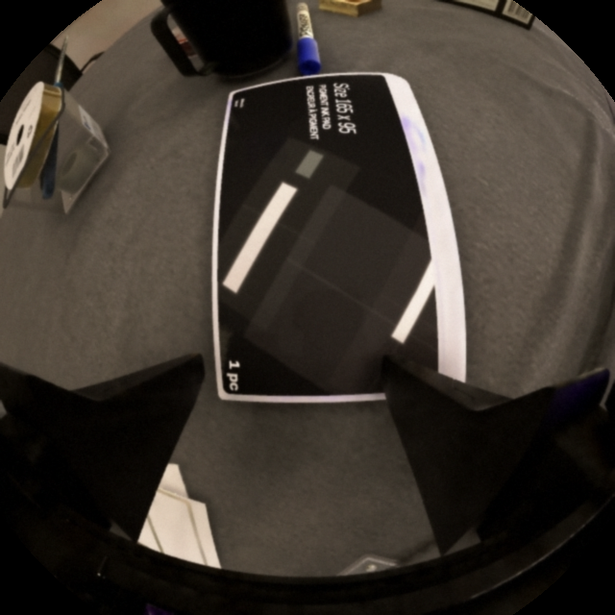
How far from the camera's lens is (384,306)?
0.346ft

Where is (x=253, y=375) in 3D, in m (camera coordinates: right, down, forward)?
(-0.025, 0.031, 0.112)

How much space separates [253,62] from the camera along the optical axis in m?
0.12

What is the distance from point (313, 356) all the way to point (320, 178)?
3.28 inches

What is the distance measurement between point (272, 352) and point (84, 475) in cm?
8.8

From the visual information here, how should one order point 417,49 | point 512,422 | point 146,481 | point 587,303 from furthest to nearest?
point 417,49
point 587,303
point 146,481
point 512,422

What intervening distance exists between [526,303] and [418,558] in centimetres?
18.3

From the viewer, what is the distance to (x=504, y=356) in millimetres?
112

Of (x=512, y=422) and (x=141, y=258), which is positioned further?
(x=141, y=258)

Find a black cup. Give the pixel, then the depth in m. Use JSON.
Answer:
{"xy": [228, 30], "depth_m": 0.088}

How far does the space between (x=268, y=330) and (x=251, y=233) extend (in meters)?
0.05

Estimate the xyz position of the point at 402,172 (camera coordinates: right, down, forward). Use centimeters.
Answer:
(4.6, -6.6, 10.7)

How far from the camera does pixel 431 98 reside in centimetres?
12.3

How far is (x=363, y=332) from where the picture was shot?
0.11 meters

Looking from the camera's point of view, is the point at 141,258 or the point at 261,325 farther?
the point at 141,258

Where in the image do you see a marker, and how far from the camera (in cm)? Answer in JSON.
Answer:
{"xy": [303, 19], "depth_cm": 12.7}

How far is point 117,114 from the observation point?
6.50 inches

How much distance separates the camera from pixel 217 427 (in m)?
0.13

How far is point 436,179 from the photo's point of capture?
4.24 inches

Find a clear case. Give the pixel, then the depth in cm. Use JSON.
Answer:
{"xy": [69, 149], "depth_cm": 11.2}

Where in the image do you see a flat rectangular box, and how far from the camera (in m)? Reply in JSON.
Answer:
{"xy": [363, 274], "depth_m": 0.107}
